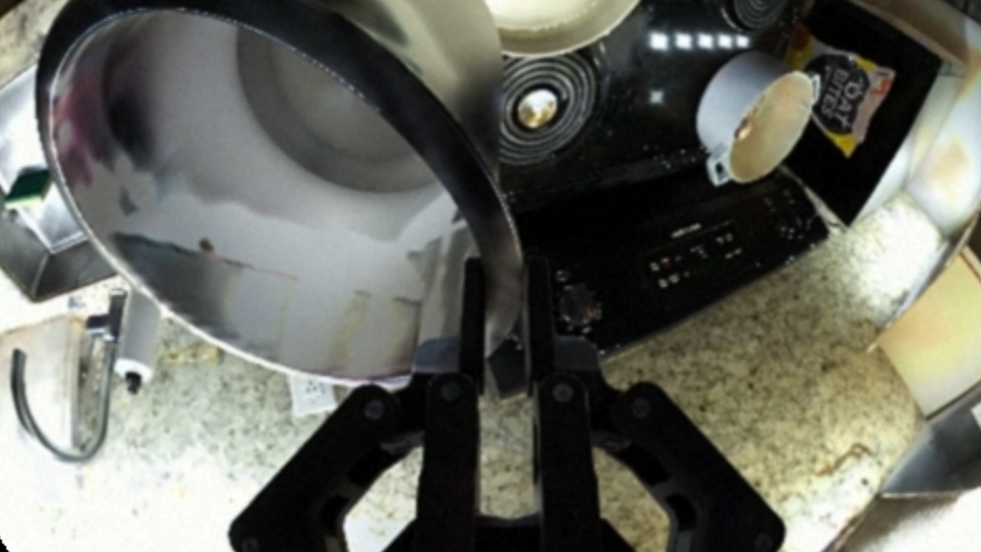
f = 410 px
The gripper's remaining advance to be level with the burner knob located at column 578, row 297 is 20.6 centimetres.
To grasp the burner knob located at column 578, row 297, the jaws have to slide right.
